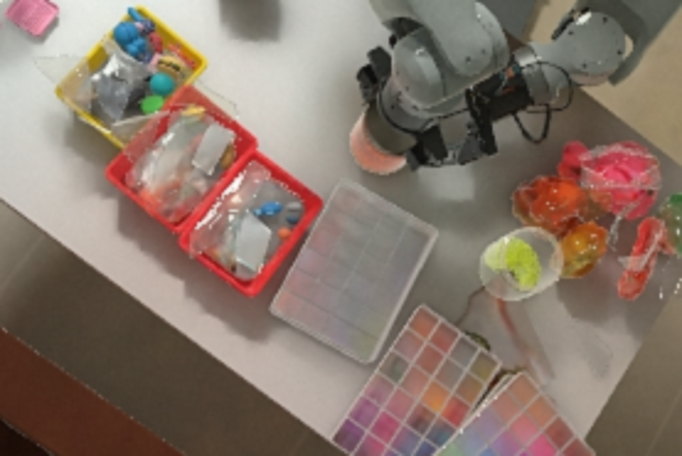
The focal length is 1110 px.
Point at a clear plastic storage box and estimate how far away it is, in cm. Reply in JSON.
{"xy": [353, 255], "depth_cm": 136.5}
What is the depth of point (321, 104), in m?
1.45
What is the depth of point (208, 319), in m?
1.35
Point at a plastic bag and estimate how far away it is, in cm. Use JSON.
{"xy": [222, 223], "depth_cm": 131.4}
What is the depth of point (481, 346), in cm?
142.1
